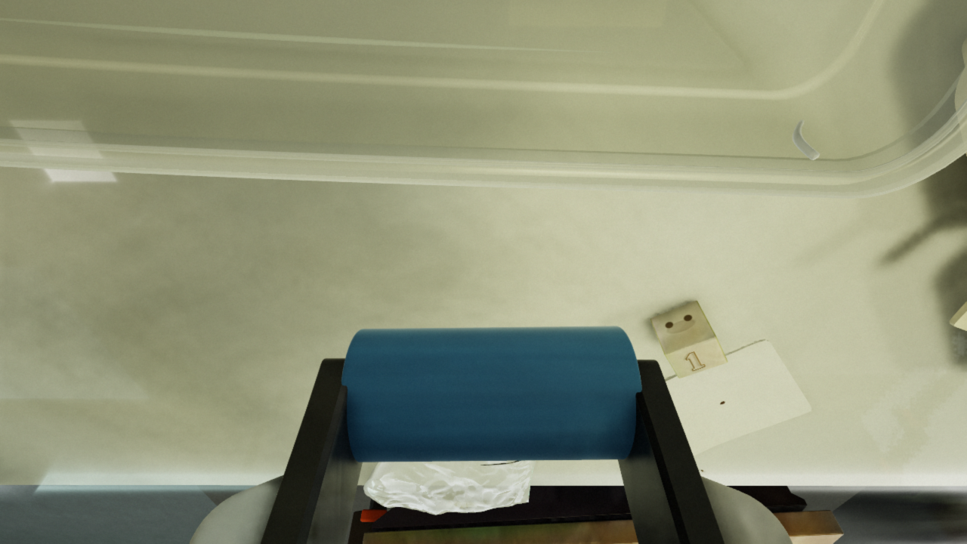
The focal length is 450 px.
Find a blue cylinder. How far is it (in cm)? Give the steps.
Location: (412, 413)
Edge pixels: (347, 395), (636, 392)
Apparent size = √((636 − 347)² + (395 − 392)²) = 289 px
Actual size ≈ 5.6 cm
Depth = focal length × actual size / apparent size = 450 × 5.6 / 289 = 8.7 cm
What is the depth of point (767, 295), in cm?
27.6
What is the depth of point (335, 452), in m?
0.08
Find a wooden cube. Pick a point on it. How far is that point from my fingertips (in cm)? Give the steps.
Where the fingertips would meet: at (490, 369), depth ≈ 10.3 cm
Wooden cube: at (682, 335), depth ≈ 26.8 cm
Forward = object depth − fingertip depth = 26.8 − 10.3 = 16.5 cm
Right of the fingertips ≈ 11.7 cm
Down from the fingertips ≈ 1.5 cm
Straight-line distance = √(forward² + right² + down²) = √(16.5² + 11.7² + 1.5²) = 20.3 cm
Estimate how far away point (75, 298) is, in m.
0.28
